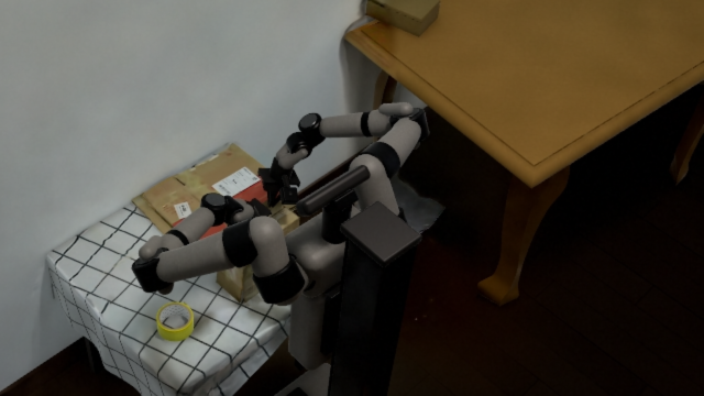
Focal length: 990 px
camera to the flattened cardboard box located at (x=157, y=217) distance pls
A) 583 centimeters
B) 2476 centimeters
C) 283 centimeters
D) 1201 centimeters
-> C) 283 centimeters
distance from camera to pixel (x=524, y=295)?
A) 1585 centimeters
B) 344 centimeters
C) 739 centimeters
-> B) 344 centimeters
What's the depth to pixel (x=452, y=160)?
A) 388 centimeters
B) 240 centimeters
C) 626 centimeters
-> A) 388 centimeters
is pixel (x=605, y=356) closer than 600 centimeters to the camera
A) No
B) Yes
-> B) Yes
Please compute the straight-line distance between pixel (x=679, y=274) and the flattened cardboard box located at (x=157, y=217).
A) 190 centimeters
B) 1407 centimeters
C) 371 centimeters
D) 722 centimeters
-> A) 190 centimeters
